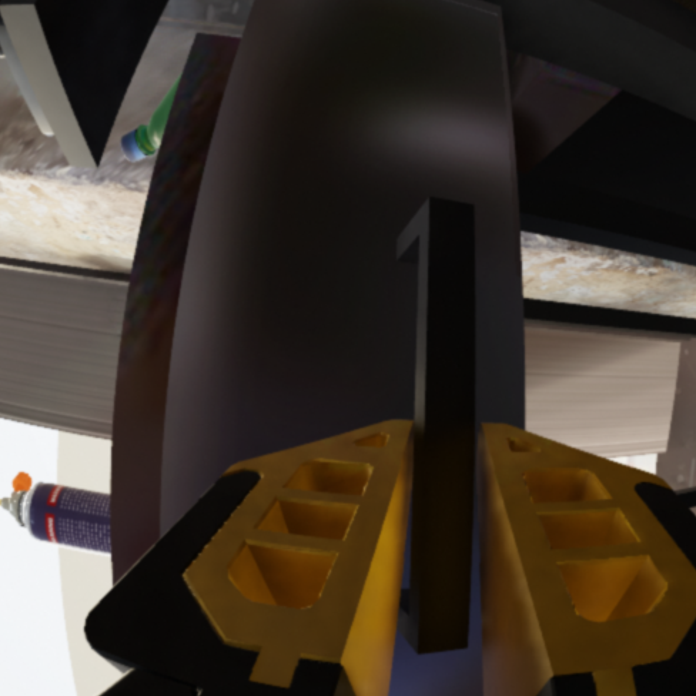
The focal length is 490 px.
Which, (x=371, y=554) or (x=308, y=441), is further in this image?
(x=308, y=441)

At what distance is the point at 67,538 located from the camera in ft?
1.35

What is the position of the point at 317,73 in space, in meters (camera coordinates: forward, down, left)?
(0.122, -0.075, 0.010)

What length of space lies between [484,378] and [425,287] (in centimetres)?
3.6

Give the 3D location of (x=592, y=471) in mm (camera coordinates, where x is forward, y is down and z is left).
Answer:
(67, 20, -36)

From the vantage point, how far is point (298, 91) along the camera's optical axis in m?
0.12

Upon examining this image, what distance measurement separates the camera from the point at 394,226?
0.391 ft

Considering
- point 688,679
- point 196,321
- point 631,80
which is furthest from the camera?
point 631,80

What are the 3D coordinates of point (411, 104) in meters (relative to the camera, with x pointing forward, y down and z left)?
(0.126, -0.068, -0.017)

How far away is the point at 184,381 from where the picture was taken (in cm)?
10.5

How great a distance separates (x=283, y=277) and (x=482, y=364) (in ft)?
0.17

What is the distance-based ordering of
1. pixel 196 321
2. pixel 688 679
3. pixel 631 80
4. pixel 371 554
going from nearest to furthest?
1. pixel 688 679
2. pixel 371 554
3. pixel 196 321
4. pixel 631 80

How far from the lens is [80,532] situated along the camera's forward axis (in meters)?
0.41

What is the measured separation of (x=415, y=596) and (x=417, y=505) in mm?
18

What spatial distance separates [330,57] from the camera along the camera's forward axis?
0.407ft

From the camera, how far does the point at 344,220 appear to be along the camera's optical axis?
0.384 ft

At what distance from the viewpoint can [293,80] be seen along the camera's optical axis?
121mm

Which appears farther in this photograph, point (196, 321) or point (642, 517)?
point (196, 321)

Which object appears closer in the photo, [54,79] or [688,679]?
[688,679]

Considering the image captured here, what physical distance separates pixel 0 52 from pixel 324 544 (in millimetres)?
209

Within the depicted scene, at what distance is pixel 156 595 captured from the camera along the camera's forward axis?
0.147 feet

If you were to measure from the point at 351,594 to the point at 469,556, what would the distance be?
0.05 meters

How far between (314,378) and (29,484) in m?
0.51
